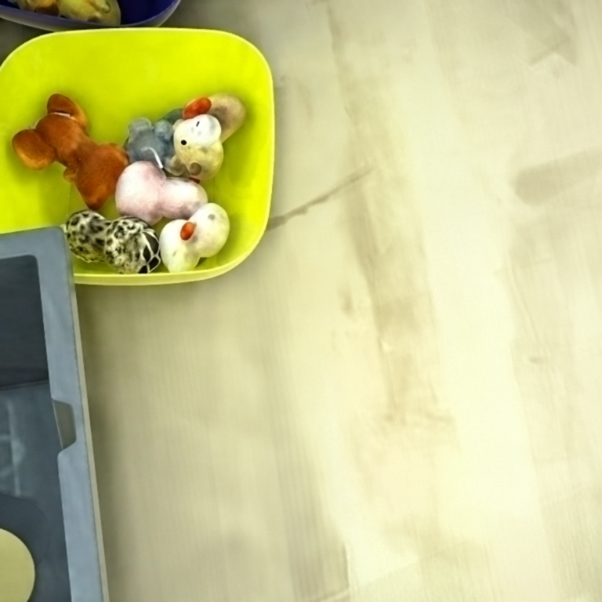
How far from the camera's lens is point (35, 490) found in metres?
1.425

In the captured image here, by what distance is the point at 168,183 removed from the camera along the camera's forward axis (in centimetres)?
149.8

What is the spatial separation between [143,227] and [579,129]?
1.065 feet

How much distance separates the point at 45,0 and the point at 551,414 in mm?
465

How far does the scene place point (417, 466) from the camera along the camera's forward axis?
1435 millimetres

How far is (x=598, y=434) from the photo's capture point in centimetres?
143.9

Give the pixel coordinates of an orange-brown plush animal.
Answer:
(61, 125)

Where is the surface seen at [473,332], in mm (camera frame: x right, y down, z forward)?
(118, 22, 1479)

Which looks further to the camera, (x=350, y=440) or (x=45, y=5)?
(x=45, y=5)

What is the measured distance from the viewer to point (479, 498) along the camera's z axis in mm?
1422

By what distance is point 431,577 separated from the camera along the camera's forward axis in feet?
4.589

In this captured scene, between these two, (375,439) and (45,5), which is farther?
(45,5)

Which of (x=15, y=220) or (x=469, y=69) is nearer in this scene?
(x=15, y=220)

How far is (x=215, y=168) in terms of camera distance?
1497 mm

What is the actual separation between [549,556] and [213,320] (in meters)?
0.284

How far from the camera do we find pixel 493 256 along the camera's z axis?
1.505m

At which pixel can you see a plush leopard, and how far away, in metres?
[137,255], 1.466 metres

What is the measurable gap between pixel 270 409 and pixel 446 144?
0.790ft

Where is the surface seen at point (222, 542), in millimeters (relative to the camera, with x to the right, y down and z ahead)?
(-52, 158, 1417)

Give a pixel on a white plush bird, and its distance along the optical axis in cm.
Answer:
(178, 238), 146.8 cm
